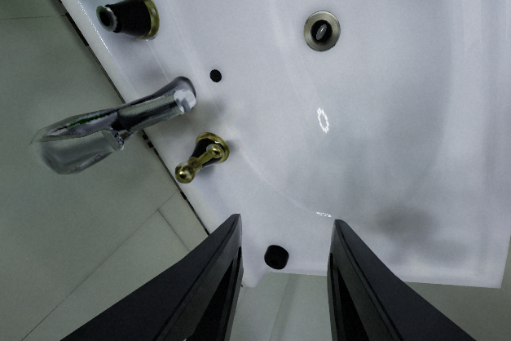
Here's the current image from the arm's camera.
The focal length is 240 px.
Determine the physical width of the sink drain stopper.
A: 2.4 in B: 1.3 in
Answer: A
Estimate how far the short black cylinder located at x=277, y=254 lies from the chrome tap located at x=109, y=135 in the physical scene.
A: 8.1 in B: 4.0 in C: 2.0 in D: 16.4 in
Answer: D
If I'm looking through this camera, how far away is the short black cylinder?
A: 30.6 in B: 19.9 in C: 13.0 in D: 8.4 in
Answer: B
